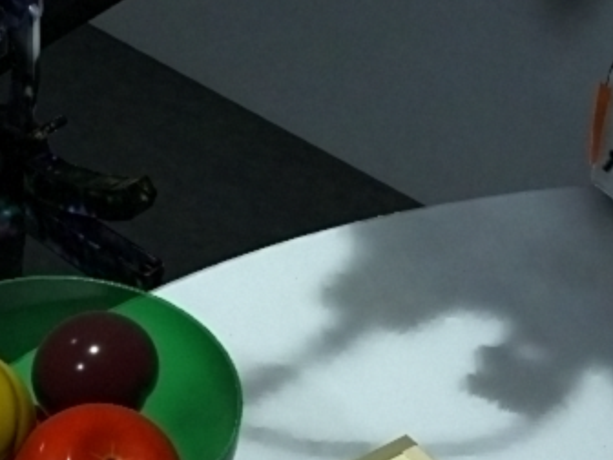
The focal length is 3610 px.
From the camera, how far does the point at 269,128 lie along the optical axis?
2981 mm

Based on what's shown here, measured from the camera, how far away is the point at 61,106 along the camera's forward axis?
299.2cm

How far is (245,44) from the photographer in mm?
2951

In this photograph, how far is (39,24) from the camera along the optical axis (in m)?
1.70

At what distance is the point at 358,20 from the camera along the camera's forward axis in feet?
9.34

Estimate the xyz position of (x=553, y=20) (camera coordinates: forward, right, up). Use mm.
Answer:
(2702, 185, 156)

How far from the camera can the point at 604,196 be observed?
1741mm

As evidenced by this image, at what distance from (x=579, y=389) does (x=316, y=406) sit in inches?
4.73

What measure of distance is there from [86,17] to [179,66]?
1.25 metres

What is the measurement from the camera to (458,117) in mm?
2822

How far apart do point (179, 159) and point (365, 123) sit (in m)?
0.16

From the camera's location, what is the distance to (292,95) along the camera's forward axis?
2942 millimetres

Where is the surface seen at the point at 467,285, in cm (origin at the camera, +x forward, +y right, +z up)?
(168.3, 7.5, -2.6)

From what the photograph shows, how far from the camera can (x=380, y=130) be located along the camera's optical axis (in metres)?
2.89

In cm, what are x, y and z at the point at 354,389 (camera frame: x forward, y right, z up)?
(162.3, 2.2, -7.2)

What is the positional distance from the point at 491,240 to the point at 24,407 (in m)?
0.31
